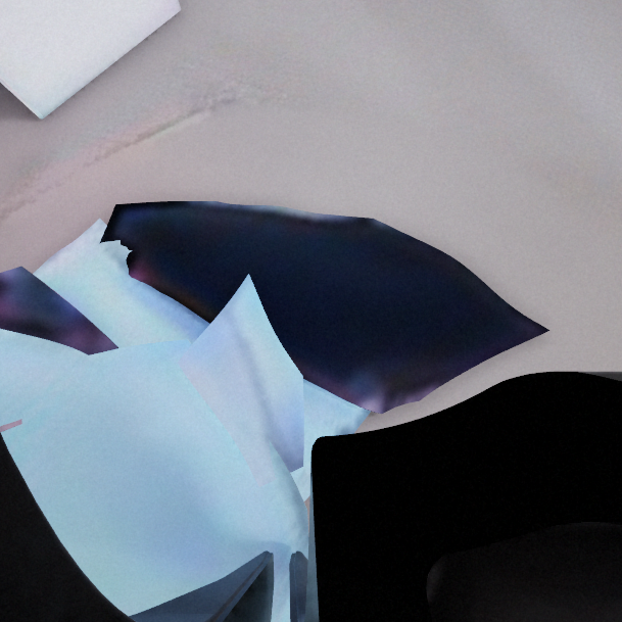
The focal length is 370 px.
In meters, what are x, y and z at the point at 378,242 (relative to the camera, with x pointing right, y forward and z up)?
(0.033, 0.182, 0.033)

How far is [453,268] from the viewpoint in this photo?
0.17m

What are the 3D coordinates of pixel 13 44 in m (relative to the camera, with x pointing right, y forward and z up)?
(-0.146, 0.180, 0.131)

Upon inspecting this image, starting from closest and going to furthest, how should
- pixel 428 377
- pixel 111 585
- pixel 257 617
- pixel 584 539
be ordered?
pixel 584 539 < pixel 257 617 < pixel 111 585 < pixel 428 377

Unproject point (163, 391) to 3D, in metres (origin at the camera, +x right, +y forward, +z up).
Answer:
(-0.047, 0.118, -0.026)

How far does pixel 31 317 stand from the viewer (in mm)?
129

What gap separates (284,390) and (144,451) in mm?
47

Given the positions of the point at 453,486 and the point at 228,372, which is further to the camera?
the point at 228,372

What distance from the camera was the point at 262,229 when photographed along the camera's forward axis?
0.18 m

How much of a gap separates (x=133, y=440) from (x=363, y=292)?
108 mm

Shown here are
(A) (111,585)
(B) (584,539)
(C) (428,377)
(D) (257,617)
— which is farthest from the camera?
(C) (428,377)

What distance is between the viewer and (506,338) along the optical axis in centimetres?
16.7

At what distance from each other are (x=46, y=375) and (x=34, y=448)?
2.3 cm

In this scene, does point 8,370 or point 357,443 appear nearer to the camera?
point 357,443

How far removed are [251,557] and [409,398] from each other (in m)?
0.08

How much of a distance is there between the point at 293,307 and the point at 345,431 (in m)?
0.06

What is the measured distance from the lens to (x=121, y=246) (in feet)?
0.56

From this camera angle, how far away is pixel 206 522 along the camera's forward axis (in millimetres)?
111

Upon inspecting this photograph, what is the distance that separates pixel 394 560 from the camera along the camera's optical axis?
22 mm

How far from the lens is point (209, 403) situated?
0.377 ft

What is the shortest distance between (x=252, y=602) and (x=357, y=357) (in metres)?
0.10

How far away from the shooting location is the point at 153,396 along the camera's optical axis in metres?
0.12

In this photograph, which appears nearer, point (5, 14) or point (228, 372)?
point (228, 372)
